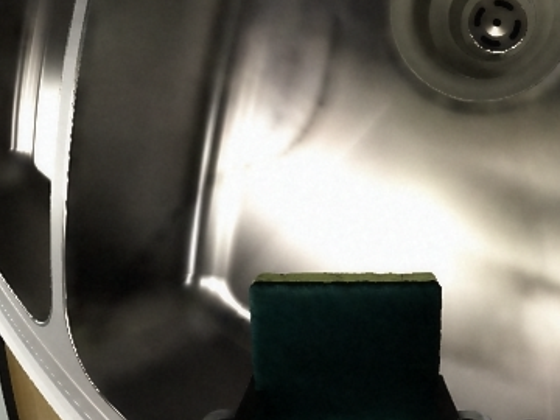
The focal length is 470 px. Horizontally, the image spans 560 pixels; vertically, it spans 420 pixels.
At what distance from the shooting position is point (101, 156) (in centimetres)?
27.7

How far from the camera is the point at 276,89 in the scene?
0.307 m

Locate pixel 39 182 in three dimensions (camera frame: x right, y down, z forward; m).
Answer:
(-0.313, -0.026, 0.553)

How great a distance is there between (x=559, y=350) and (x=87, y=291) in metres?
0.296

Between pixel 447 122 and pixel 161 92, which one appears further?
pixel 161 92

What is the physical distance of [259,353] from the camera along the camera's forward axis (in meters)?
0.170

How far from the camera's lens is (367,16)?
0.858 ft

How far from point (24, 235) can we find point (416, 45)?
16.98 inches

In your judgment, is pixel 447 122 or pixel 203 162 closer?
pixel 447 122

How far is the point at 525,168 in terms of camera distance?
0.219 meters

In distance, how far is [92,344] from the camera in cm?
30.5

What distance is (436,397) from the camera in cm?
15.7

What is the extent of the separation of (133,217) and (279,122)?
0.120 m

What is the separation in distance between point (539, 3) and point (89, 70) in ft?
0.885

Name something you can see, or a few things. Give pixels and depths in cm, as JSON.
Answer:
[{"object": "drain strainer", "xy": [498, 22], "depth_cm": 25.9}]

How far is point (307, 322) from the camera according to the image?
166mm

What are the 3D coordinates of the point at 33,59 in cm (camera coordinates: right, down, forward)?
(-33.1, -18.2, 53.5)

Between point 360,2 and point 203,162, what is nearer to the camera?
point 360,2
